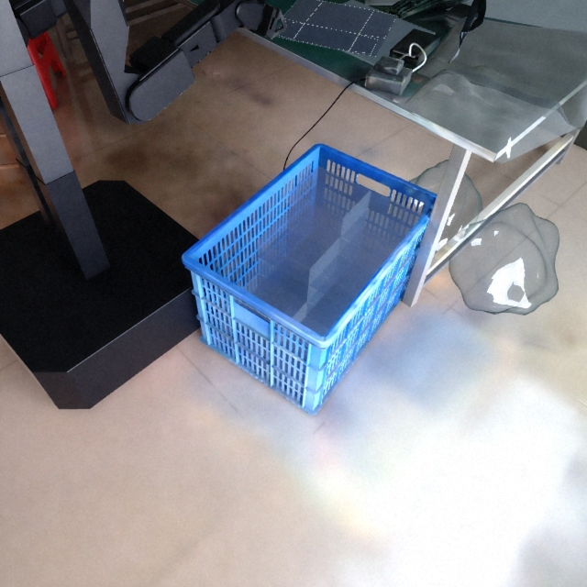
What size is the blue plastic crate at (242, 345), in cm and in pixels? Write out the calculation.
Actual size ≈ 77.3 cm
Opposite edges: (229, 361), (374, 166)
Apparent size = sqrt((374 - 229)^2 + (361 - 166)^2) = 243 px
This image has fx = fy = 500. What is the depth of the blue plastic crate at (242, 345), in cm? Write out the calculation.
Distance = focal length * actual size / apparent size = 500 * 77.3 / 243 = 159.1 cm
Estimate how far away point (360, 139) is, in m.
2.379
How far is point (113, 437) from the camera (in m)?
1.427
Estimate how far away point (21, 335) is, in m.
1.344
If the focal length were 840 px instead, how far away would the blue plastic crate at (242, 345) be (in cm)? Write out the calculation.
Distance = focal length * actual size / apparent size = 840 * 77.3 / 243 = 267.2 cm
